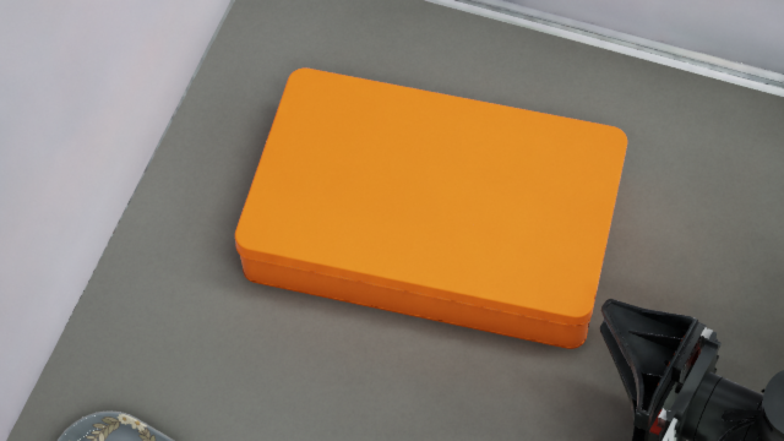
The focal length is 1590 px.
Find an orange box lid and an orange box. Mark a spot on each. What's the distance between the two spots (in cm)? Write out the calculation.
Orange box lid: at (374, 180), depth ≈ 142.9 cm
Orange box: at (333, 289), depth ≈ 142.6 cm
Gap in the image plane ≈ 10.4 cm
Depth gap = 142.9 − 142.6 = 0.3 cm
Total distance = √(gap in the image plane² + depth gap²) = √(10.4² + 0.3²) = 10.4 cm
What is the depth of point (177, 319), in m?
1.44
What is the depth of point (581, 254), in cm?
138.5
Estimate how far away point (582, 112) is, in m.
1.54
